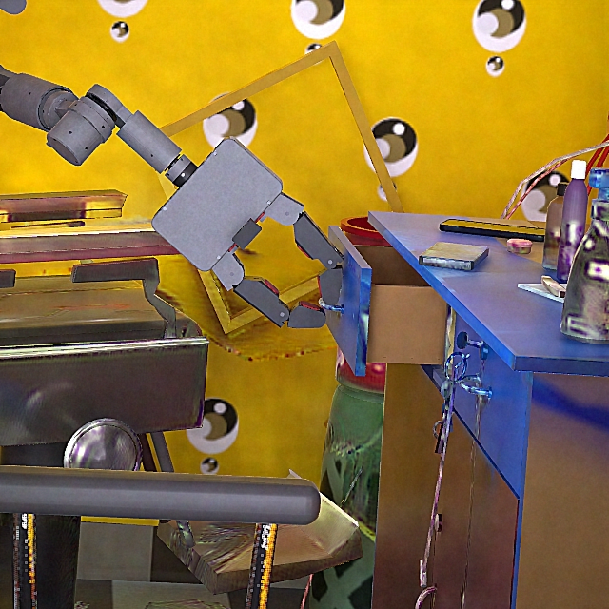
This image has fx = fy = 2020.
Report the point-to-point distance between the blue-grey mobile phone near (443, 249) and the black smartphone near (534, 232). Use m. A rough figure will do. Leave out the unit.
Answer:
0.3
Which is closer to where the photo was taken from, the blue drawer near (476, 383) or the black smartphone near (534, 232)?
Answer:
blue drawer
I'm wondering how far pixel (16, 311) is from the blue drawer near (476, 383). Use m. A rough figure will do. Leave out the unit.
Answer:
1.0
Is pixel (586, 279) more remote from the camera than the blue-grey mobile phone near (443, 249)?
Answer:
no
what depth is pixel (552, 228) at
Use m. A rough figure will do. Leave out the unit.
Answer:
2.7
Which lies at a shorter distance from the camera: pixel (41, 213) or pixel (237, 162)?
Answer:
pixel (237, 162)
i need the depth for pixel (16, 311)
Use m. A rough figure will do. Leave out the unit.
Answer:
3.3
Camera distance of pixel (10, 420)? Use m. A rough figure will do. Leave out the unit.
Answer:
3.1
